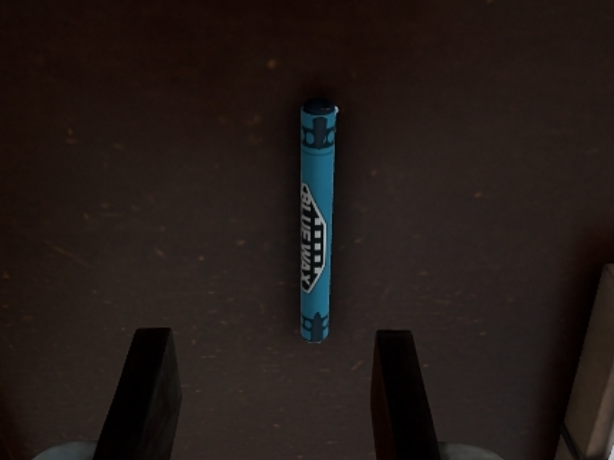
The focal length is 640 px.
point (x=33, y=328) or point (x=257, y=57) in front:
point (x=257, y=57)
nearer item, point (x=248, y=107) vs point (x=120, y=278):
point (x=248, y=107)
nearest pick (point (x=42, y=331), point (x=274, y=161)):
point (x=274, y=161)
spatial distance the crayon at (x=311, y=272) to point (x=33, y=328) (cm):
9.2
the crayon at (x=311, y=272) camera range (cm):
17.6
